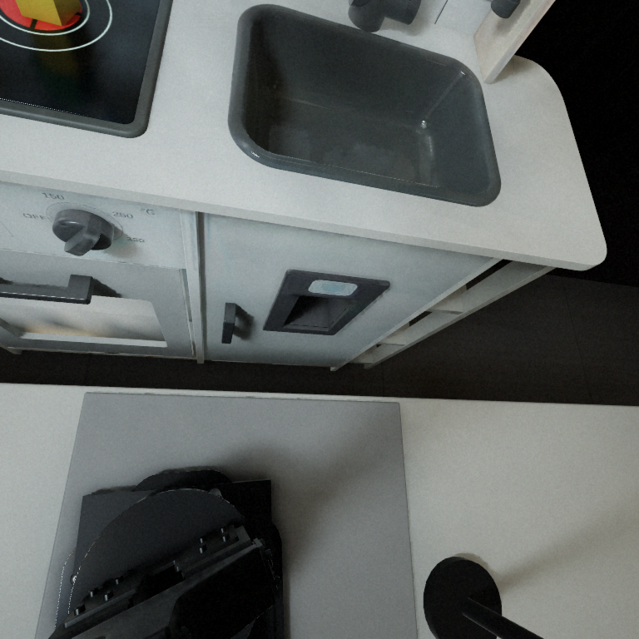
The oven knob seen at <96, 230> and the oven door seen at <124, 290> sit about 14.9 centimeters from each other.
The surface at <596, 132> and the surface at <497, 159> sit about 141.2 centimeters from each other.
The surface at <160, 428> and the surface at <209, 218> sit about 17.4 centimeters from each other.
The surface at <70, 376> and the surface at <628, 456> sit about 85.6 centimeters from each other.
